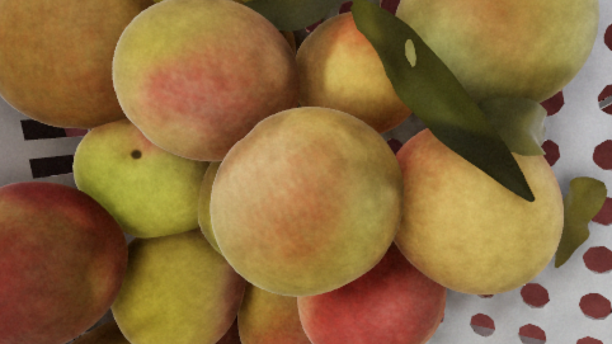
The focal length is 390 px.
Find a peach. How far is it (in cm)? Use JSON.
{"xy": [274, 232], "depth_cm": 9.5}
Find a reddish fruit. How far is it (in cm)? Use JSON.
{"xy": [65, 269], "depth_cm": 12.5}
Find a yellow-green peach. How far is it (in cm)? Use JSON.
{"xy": [170, 271], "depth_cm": 14.9}
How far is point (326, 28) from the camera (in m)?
0.13
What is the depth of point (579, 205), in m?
0.14
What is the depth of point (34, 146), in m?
0.17
